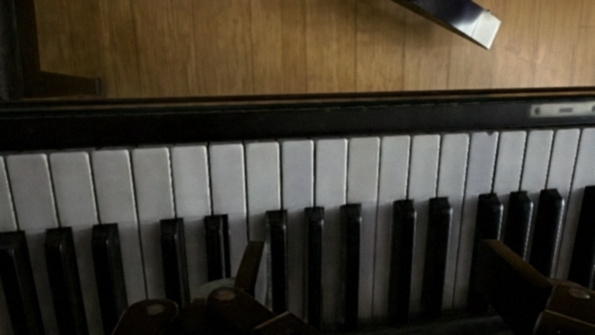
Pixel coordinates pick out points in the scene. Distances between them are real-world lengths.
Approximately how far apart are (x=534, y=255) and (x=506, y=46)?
0.97 m

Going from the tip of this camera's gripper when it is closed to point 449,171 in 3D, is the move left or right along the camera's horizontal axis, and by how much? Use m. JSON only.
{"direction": "right", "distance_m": 0.083}

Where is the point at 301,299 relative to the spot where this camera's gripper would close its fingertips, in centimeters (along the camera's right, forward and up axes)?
(-2.7, 11.7, -6.2)

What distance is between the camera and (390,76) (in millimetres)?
1041

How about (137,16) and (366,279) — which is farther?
(137,16)

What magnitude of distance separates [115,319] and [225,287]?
7.17 inches

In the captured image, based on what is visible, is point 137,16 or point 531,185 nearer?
point 531,185

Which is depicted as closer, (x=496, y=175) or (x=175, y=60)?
(x=496, y=175)

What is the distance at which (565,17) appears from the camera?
1108 millimetres

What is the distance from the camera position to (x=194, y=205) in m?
0.25

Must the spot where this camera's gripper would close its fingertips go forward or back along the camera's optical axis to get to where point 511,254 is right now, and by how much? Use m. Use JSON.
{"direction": "back", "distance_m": 0.030}

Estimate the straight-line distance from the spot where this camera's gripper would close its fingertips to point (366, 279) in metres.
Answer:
0.14

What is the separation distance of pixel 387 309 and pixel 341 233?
0.272 feet

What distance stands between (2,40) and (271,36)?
0.61 metres

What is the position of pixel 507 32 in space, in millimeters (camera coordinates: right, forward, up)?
(600, 1081, 387)

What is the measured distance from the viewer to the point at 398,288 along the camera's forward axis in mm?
286

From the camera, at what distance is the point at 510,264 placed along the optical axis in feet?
0.43

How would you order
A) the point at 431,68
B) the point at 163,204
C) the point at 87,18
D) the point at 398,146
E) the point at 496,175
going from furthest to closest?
1. the point at 431,68
2. the point at 87,18
3. the point at 496,175
4. the point at 398,146
5. the point at 163,204

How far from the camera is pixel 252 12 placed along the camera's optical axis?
942 millimetres

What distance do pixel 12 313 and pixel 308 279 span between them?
189 mm

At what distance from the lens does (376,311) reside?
0.982 ft

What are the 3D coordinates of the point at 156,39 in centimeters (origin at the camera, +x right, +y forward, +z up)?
(-34.0, 91.3, 31.0)

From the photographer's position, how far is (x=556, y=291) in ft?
0.35

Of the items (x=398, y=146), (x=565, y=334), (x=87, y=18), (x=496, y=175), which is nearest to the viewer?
(x=565, y=334)

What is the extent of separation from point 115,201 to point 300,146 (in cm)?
12.4

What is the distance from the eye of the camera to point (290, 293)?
0.28 meters

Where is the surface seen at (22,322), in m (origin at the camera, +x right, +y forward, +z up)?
(-0.173, 0.238, -0.098)
